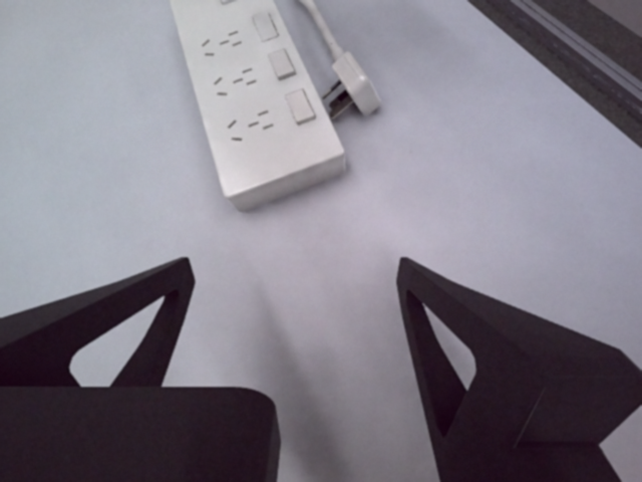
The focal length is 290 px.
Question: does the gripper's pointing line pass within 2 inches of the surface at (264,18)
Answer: no

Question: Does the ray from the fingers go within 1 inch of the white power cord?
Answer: no

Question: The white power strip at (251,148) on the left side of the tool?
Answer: yes

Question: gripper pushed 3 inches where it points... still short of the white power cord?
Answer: yes

